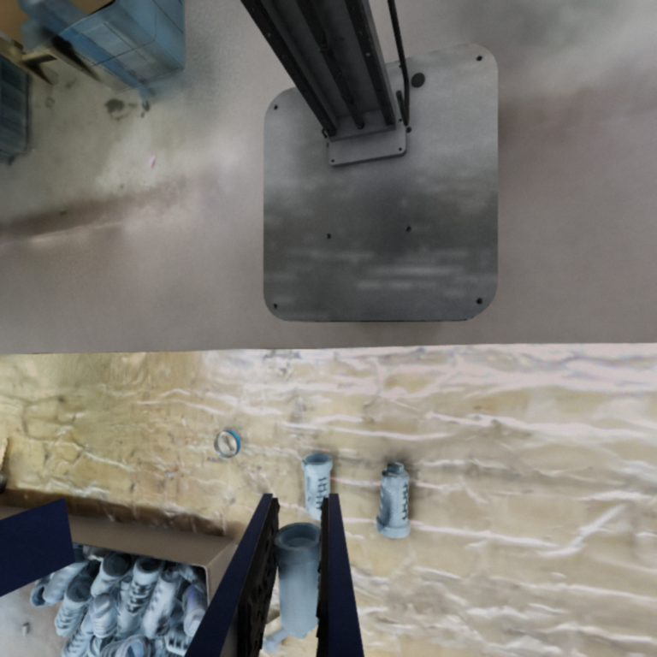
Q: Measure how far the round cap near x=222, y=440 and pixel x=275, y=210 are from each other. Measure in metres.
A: 0.708
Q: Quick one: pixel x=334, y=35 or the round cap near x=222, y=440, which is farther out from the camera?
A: pixel x=334, y=35
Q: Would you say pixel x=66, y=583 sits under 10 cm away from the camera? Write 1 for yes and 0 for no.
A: 0
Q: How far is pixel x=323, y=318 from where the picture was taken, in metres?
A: 0.793
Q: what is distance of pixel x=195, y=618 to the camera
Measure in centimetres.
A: 19.3
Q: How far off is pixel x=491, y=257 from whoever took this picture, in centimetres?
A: 67.6
